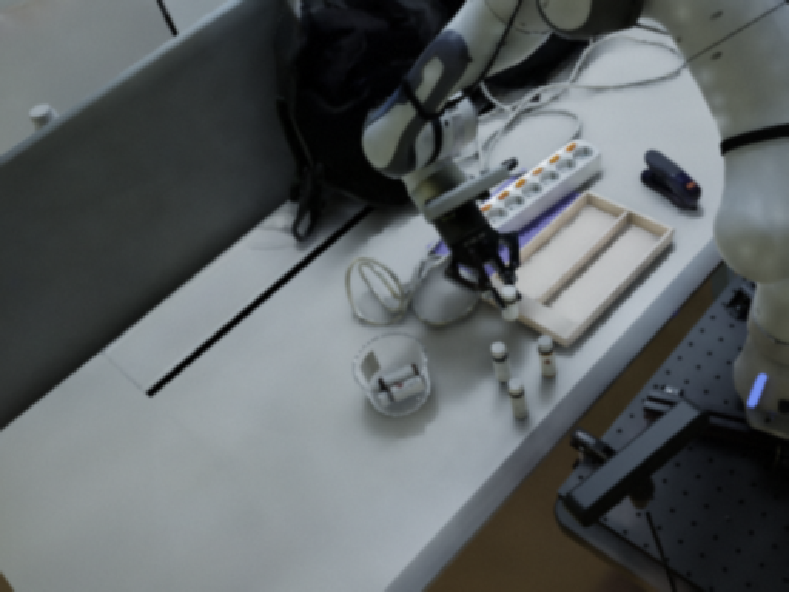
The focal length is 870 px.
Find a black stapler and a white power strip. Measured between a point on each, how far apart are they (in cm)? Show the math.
Black stapler: pixel (672, 185), depth ≈ 148.3 cm
White power strip: pixel (523, 207), depth ≈ 152.7 cm
Difference across the image ≈ 25.2 cm
Depth difference = 152.7 - 148.3 = 4.4 cm
Distance = √(difference across the image² + depth difference²) = √(25.2² + 4.4²) = 25.6 cm
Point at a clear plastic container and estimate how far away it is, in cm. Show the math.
Position in the image: (378, 359)
Edge pixels: (391, 333), (391, 414)
Size in pixels = 414 - 333 = 81 px
True size ≈ 12.8 cm
Depth = focal length · true size / size in pixels = 870 · 12.8 / 81 = 137.5 cm
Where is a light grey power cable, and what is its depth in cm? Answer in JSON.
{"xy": [581, 59], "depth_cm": 181.1}
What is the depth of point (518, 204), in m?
1.562
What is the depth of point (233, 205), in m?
1.674
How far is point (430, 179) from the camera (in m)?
1.317
